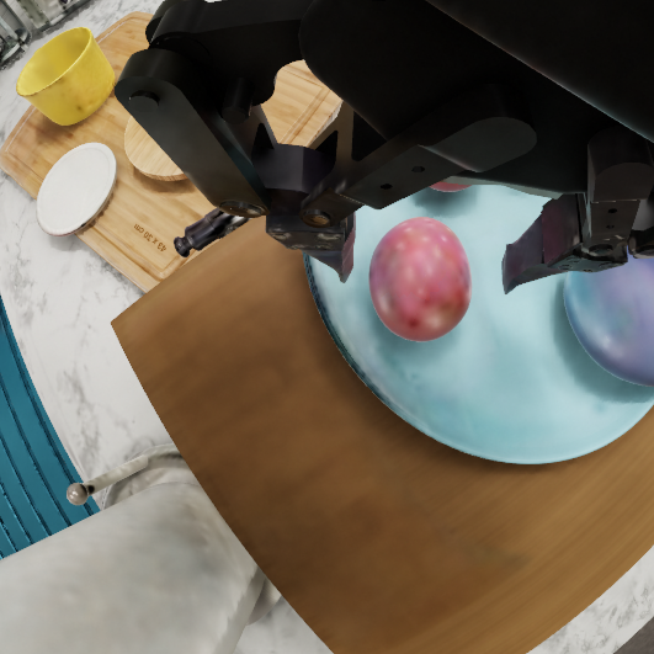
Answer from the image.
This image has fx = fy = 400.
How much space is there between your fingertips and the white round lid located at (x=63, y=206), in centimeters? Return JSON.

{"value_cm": 39.0}

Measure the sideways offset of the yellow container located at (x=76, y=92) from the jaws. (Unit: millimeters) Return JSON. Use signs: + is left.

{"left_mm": 340}

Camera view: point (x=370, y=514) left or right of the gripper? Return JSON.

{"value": "left"}

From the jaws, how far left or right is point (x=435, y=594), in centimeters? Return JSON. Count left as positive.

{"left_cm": -1.5}

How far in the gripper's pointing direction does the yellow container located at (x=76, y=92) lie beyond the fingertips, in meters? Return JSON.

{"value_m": 0.097}

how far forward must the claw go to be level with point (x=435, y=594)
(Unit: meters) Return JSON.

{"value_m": 0.032}

